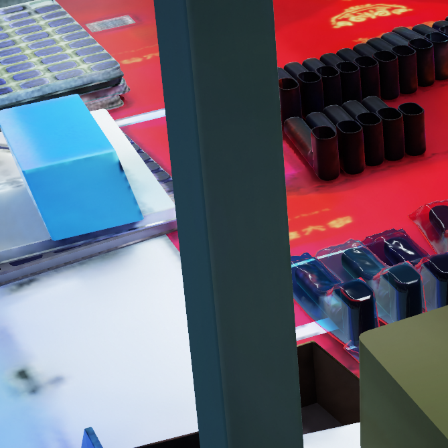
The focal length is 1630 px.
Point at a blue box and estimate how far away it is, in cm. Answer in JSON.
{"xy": [57, 130], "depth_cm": 154.6}
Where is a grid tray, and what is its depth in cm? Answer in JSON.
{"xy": [60, 51], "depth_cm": 188.4}
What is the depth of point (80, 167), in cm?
149.4
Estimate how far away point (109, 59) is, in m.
1.853
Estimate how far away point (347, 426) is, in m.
1.151
